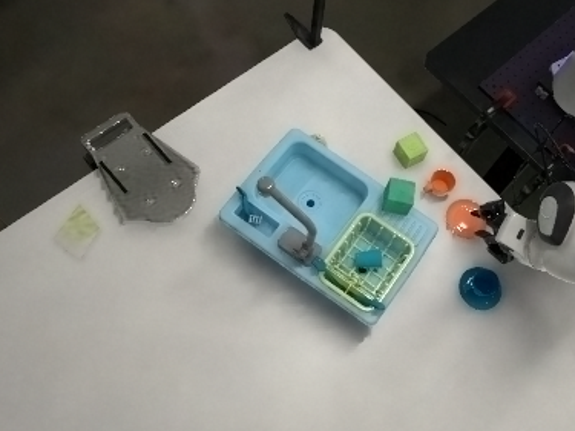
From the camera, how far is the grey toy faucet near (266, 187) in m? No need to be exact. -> approx. 1.1 metres
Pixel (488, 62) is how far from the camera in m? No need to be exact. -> approx. 1.5 metres
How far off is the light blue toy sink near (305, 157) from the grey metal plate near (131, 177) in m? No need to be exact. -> approx. 0.4 metres
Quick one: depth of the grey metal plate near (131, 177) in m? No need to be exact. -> approx. 1.4 metres
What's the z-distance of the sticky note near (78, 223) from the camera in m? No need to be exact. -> approx. 1.4 metres
